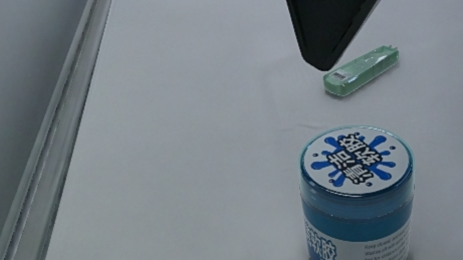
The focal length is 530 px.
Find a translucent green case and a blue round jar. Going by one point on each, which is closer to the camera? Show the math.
Translucent green case: pixel (350, 71), depth ≈ 49.5 cm
Blue round jar: pixel (372, 249), depth ≈ 30.1 cm
Depths: 30.1 < 49.5
Answer: blue round jar
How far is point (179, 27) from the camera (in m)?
0.659
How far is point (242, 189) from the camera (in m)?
0.409
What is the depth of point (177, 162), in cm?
44.8
